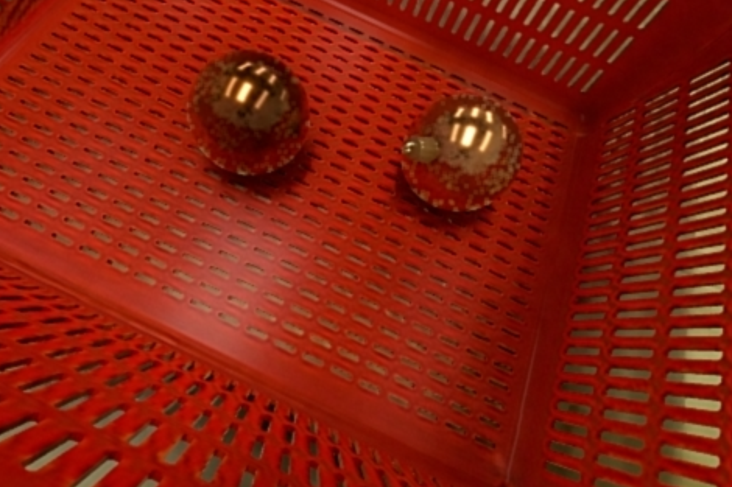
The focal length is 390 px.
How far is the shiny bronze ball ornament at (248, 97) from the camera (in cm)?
14.2
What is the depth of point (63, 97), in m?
0.176
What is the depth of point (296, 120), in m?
0.145
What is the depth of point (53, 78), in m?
0.178
